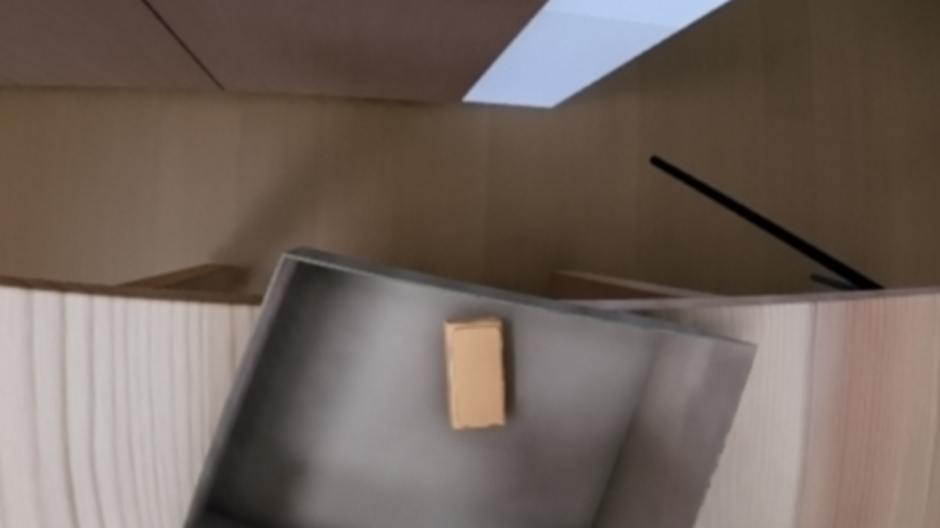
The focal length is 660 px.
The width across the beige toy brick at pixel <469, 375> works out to 0.7 in.
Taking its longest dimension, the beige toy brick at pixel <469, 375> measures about 1.3 in.
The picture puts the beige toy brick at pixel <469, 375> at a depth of 7.3 in.
